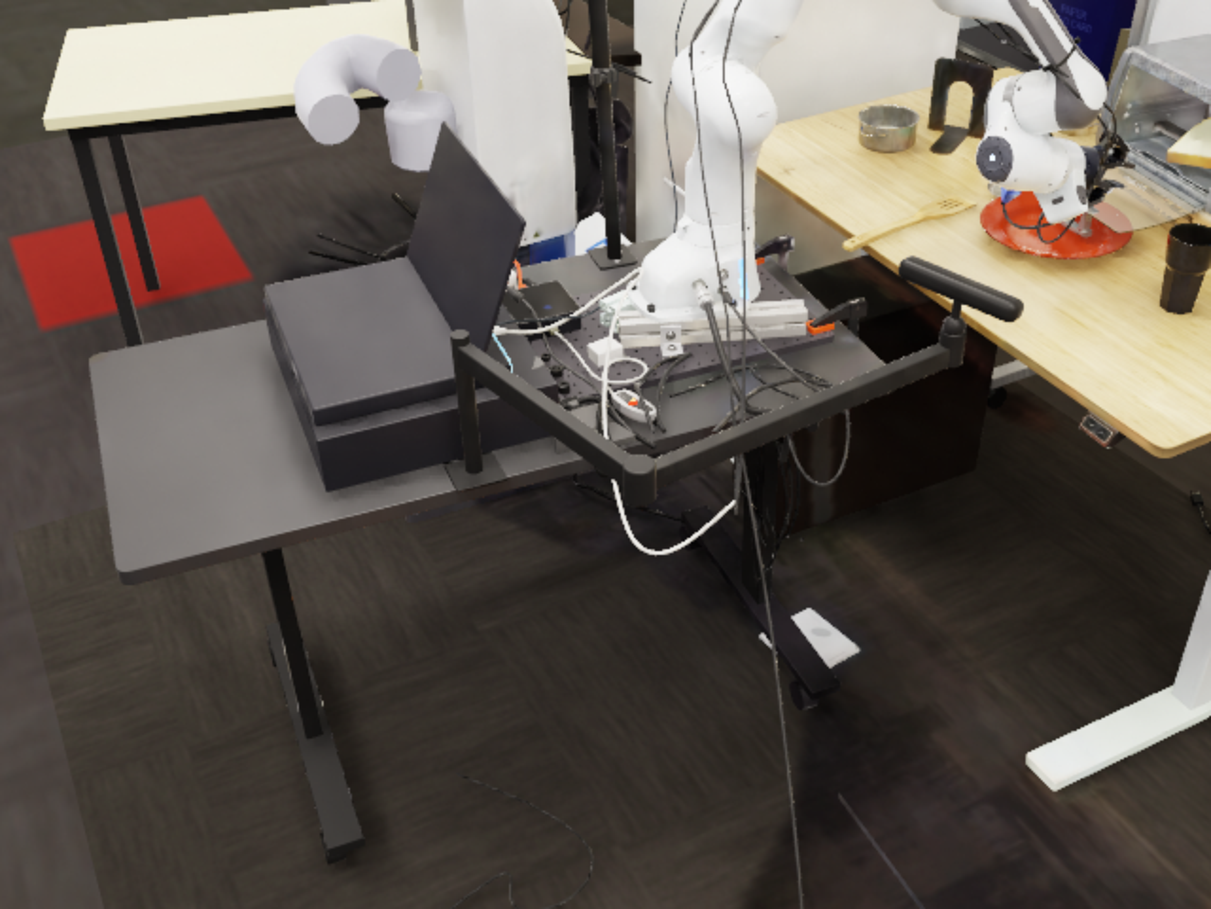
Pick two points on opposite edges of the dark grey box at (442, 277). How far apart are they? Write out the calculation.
True span ≈ 40.0 cm
Opposite edges: (306, 403), (516, 209)
Span in pixels = √((516 − 306)² + (403 − 209)²) = 286 px
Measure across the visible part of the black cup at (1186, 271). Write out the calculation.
True span ≈ 14.2 cm
Opposite edges: (1182, 314), (1191, 223)
Span in pixels = √((1191 − 1182)² + (314 − 223)²) = 91 px
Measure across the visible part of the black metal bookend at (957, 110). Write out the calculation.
True span ≈ 17.6 cm
Opposite edges: (952, 153), (965, 60)
Span in pixels = √((965 − 952)² + (153 − 60)²) = 94 px
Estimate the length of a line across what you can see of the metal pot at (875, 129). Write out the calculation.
True span ≈ 11.3 cm
Opposite edges: (859, 128), (917, 128)
Span in pixels = 917 − 859 = 58 px
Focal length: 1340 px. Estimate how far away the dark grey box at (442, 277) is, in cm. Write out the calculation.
Depth = focal length × true span ÷ span in pixels = 1340 × 40.0 ÷ 286 = 187.4 cm
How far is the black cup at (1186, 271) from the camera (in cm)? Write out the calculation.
Depth = focal length × true span ÷ span in pixels = 1340 × 14.2 ÷ 91 = 209.1 cm
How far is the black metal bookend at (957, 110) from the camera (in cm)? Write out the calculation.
Depth = focal length × true span ÷ span in pixels = 1340 × 17.6 ÷ 94 = 250.9 cm
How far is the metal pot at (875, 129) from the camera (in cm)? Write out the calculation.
Depth = focal length × true span ÷ span in pixels = 1340 × 11.3 ÷ 58 = 261.1 cm
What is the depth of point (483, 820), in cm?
235.5
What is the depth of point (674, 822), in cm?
234.2
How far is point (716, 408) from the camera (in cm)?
206.2
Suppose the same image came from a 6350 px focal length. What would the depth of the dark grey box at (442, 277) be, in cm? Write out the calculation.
Depth = focal length × true span ÷ span in pixels = 6350 × 40.0 ÷ 286 = 888.1 cm
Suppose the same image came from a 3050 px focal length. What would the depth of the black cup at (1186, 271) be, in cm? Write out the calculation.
Depth = focal length × true span ÷ span in pixels = 3050 × 14.2 ÷ 91 = 475.9 cm
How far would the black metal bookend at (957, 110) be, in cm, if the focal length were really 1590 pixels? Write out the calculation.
Depth = focal length × true span ÷ span in pixels = 1590 × 17.6 ÷ 94 = 297.7 cm
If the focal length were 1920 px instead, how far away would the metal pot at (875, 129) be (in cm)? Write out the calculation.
Depth = focal length × true span ÷ span in pixels = 1920 × 11.3 ÷ 58 = 374.1 cm
